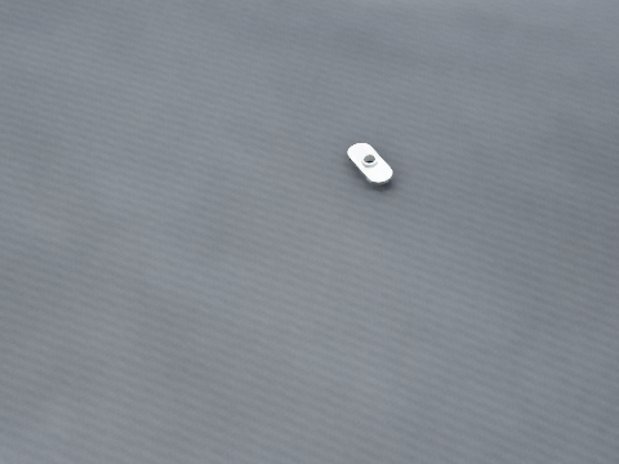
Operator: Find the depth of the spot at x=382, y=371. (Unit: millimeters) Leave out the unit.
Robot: 403
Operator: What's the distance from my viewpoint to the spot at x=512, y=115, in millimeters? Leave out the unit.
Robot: 473
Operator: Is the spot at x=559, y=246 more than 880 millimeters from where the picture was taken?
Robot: No
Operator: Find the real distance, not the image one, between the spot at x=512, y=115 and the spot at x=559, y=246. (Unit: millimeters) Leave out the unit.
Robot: 72
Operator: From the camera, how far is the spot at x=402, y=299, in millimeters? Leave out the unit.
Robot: 421
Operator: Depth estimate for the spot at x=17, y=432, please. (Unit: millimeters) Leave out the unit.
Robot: 403
